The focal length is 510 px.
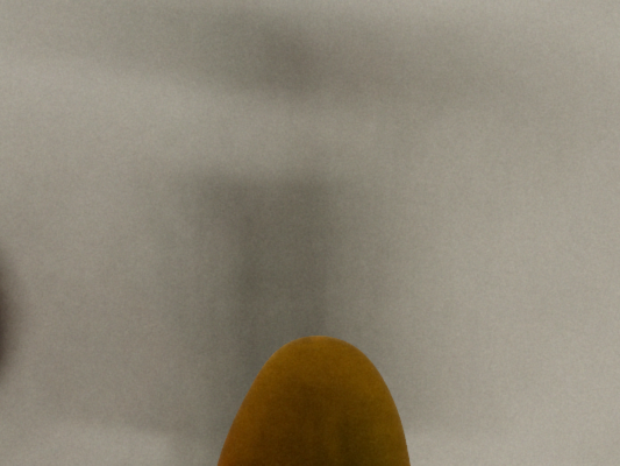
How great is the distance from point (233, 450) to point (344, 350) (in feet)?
0.101

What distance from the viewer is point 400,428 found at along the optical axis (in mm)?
110

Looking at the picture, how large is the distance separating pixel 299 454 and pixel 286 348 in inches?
0.87

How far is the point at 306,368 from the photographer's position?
104 millimetres

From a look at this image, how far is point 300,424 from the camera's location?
99mm

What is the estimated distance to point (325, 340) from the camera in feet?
0.367

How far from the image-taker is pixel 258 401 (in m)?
0.105

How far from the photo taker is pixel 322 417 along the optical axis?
9.9cm

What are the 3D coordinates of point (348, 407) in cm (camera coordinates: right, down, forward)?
(0.8, 3.4, 10.1)

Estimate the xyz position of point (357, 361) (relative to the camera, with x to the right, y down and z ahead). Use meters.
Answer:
(0.010, 0.027, 0.108)

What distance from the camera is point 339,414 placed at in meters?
0.100

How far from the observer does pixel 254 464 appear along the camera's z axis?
3.94 inches

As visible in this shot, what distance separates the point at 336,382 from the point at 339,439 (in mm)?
11

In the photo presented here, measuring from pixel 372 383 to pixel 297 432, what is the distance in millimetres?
19

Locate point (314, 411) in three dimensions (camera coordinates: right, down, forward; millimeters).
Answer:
(1, 35, 100)

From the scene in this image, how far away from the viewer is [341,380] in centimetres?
10.3

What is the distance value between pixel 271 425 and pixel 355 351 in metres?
0.024
